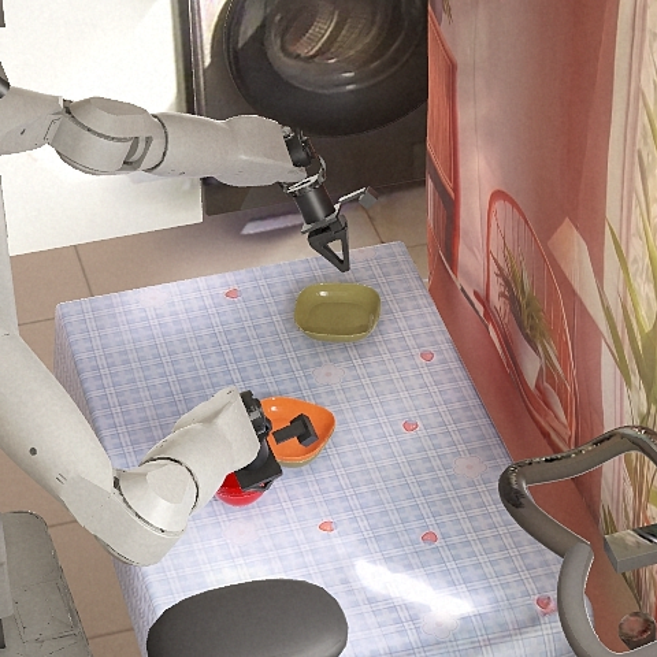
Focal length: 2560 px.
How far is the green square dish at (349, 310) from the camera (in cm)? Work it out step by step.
Actual size ≈ 14.6 cm
Edges: (294, 312), (380, 312)
Apparent size = 380 - 294 = 86 px
Distance = focal length × actual size / apparent size = 2560 × 14.6 / 86 = 434.6 cm
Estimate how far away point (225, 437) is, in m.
3.58
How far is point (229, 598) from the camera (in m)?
3.30
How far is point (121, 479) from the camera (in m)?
3.31
